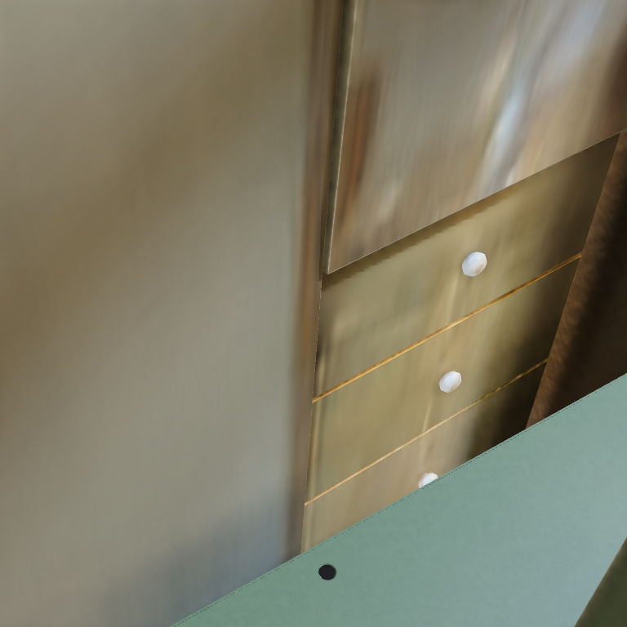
**what's the gap in depth from the spot at pixel (322, 137) to the spot at pixel (511, 402)
[cm]**
41.4 cm

**Between the spot at pixel (239, 186) and the spot at pixel (511, 402), what's the distance in cm?**
50.5 cm

**depth from camera for the spot at pixel (454, 326)
[cm]**
83.0 cm

**Could you estimate how far the spot at pixel (542, 273) is from the camera in cm?**
86.6 cm

**What's the depth of the spot at pixel (575, 41) in this frame in cm?**
66.4 cm

**What distance separates the spot at pixel (239, 186) from the camera in cm?**
56.3 cm

**Is distance camera to the spot at pixel (354, 421) smaller than 160 cm? True or false?**
true

